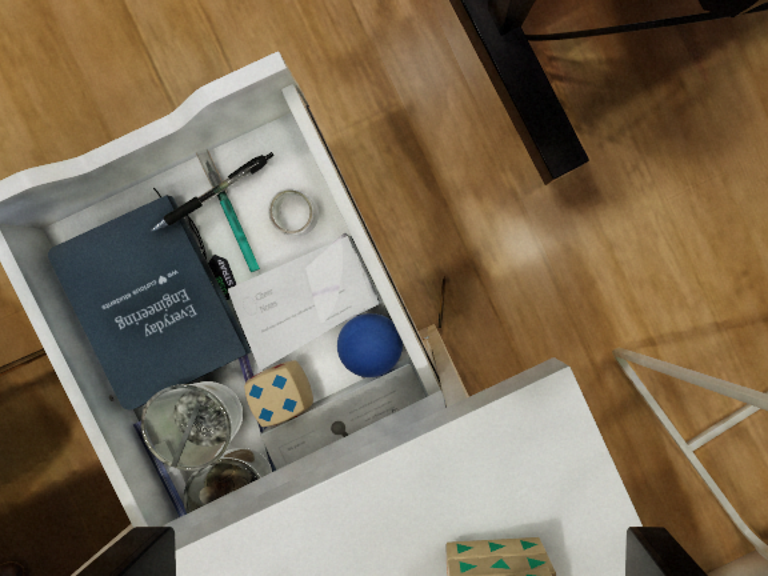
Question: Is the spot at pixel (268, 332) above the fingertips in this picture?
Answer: Yes.

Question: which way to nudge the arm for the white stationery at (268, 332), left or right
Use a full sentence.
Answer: The white stationery is positioned to the gripper's left.

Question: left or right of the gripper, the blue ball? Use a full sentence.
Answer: Relative to the gripper, the blue ball is on the left.

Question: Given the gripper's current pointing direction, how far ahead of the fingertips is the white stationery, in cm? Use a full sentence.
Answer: The white stationery lies ahead of the gripper tips, along the gripper axis, by 40.2 centimetres.

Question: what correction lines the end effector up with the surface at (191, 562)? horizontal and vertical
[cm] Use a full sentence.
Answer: To face the surface at (191, 562) head-on, the hand should translate 13.5 centimetres to the left and 11.1 centimetres down.

